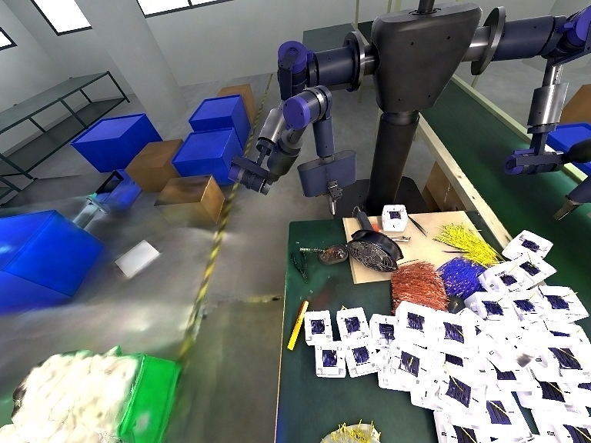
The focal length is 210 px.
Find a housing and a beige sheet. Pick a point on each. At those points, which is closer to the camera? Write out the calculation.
Housing: pixel (317, 324), depth: about 62.7 cm
Beige sheet: pixel (413, 251), depth: about 79.3 cm
Compare the depths: 62.7 < 79.3
Closer: housing
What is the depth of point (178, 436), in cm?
110.6
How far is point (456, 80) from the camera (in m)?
1.646
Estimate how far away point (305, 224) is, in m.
0.945
